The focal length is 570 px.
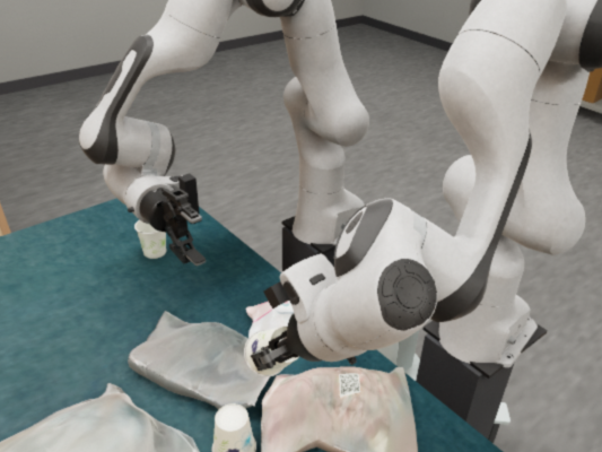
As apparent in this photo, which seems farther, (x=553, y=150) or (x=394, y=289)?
(x=553, y=150)

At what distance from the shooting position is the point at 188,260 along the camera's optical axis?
108.5 cm

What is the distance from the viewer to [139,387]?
1047 mm

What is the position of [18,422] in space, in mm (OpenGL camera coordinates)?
(-483, -336, -982)

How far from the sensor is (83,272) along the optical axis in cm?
132.0

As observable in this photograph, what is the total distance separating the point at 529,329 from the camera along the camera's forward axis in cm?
117.2

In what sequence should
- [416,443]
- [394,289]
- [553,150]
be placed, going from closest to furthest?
[394,289]
[553,150]
[416,443]

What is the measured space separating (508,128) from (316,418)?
575 millimetres

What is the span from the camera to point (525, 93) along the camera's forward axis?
64.1cm

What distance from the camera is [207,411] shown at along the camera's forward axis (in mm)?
1002

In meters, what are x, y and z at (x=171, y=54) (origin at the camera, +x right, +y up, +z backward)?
(-0.233, 0.309, -1.037)

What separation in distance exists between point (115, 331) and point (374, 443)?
0.572 meters

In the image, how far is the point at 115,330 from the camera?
1.167m

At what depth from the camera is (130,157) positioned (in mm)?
1106

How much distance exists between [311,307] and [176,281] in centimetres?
70.2

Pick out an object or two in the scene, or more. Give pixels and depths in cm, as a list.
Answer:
- white paper cup (234, 424): 89.0 cm
- pale frosted bag (123, 450): 88.9 cm

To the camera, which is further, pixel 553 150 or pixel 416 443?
pixel 416 443

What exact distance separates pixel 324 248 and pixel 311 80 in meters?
0.421
